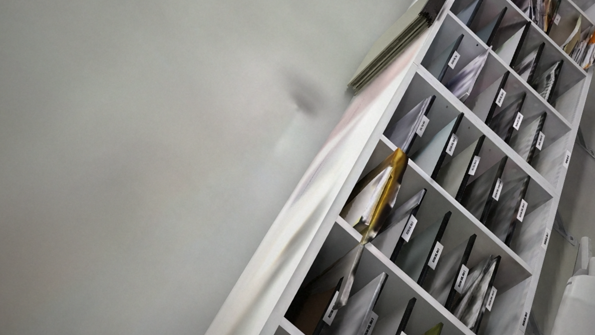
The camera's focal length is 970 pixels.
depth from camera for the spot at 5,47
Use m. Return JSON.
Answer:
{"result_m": 1.75}
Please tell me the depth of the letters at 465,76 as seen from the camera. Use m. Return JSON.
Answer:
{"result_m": 2.09}
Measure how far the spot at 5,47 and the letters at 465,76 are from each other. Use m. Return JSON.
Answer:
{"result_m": 0.95}
